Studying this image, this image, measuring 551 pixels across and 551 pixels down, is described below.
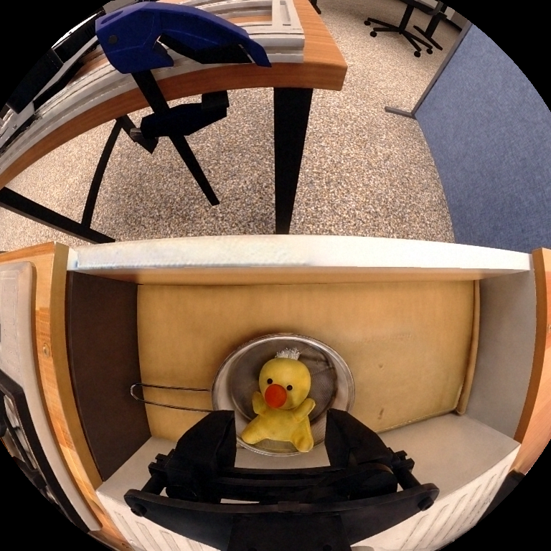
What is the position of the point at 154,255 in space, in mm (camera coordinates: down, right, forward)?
(-9, -54, 88)

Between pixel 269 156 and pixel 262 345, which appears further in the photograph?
pixel 269 156

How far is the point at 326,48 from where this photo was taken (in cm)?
9.6

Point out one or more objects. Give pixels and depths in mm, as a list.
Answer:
- yellow stuffed duck (283,373): 131 mm

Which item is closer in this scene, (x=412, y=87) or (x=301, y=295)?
(x=301, y=295)

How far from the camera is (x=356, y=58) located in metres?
0.768

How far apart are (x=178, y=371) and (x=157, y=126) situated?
0.636 feet

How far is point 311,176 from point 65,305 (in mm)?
694

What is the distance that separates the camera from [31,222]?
652 mm

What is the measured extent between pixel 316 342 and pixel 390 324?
0.075 metres

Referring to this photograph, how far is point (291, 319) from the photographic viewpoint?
162mm

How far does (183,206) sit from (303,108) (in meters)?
0.574

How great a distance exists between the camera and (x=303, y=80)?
11.0 centimetres

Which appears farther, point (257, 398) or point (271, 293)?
point (271, 293)

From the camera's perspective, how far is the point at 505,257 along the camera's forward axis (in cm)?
8.9

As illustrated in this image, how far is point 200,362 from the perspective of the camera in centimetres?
15.8

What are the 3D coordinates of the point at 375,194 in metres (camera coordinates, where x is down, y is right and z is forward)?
(-0.268, 0.329, 0.641)

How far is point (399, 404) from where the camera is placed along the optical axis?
0.519 feet
